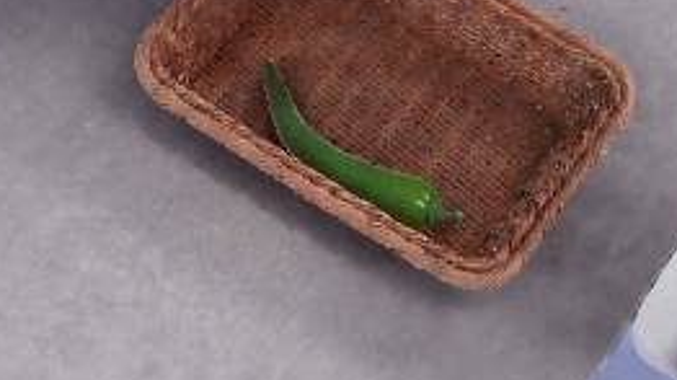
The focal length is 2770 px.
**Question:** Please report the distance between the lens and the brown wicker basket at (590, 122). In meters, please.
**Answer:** 1.80 m

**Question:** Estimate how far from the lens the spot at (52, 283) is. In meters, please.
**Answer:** 1.80 m

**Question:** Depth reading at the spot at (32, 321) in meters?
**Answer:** 1.79 m

